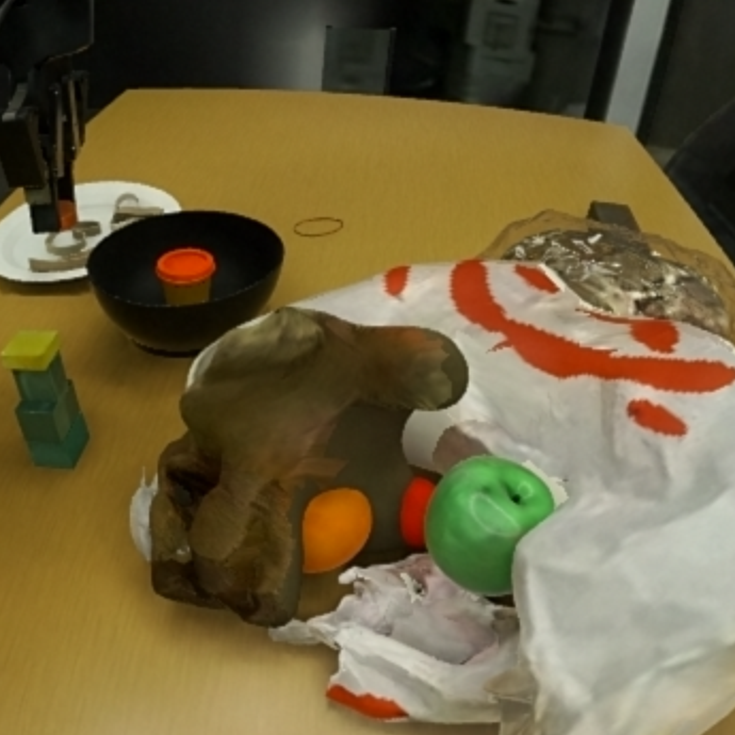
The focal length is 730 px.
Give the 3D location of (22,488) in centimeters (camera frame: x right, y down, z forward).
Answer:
(-24.7, 7.9, 47.8)

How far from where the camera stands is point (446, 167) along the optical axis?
0.975m

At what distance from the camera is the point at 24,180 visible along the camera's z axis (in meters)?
0.445

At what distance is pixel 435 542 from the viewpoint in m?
0.380

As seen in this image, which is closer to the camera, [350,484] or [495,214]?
[350,484]

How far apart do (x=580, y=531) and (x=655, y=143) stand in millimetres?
1767

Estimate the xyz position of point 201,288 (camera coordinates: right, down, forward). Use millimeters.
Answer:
(-142, -67, 612)

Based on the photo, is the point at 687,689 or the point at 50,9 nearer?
the point at 687,689

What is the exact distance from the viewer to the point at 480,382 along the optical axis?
44.9 centimetres

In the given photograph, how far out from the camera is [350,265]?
737mm

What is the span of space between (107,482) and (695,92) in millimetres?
1799

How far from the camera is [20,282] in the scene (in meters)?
0.696

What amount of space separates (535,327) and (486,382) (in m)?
0.051

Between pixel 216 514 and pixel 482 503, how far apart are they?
137 mm

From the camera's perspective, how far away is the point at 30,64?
417mm

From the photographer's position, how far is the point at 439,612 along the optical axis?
1.246ft
